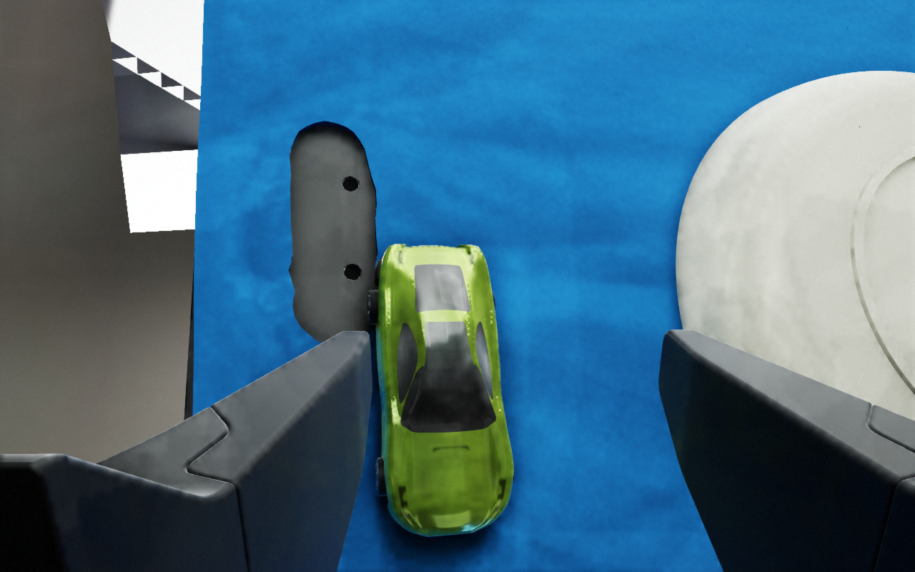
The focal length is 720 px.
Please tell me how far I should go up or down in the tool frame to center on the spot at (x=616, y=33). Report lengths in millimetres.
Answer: 41 mm up.
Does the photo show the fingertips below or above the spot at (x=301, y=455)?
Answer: Above.
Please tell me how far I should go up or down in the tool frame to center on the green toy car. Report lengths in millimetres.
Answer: 48 mm down.
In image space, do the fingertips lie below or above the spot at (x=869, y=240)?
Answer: Below.
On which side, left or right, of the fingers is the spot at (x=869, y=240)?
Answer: Right.
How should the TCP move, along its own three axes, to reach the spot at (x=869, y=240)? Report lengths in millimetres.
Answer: 116 mm right, 15 mm down and 109 mm forward.
